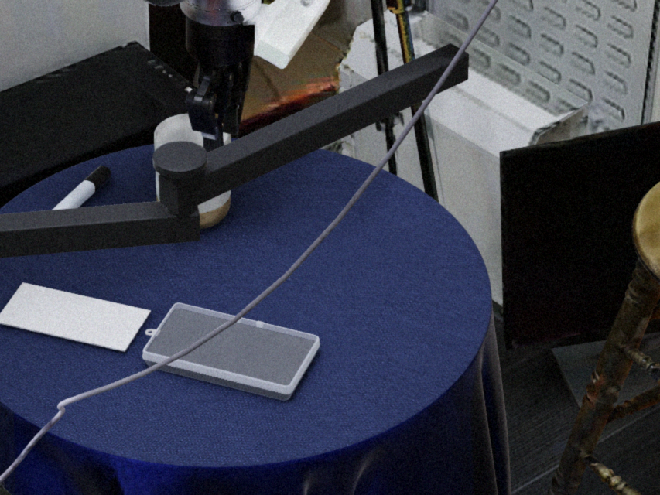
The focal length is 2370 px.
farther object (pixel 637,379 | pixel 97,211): pixel 637,379
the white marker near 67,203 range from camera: 2.75 meters
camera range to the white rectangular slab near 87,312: 2.60 meters
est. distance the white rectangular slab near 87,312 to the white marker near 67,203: 0.20 meters
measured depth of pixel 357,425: 2.46 meters
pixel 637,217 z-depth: 3.02 meters
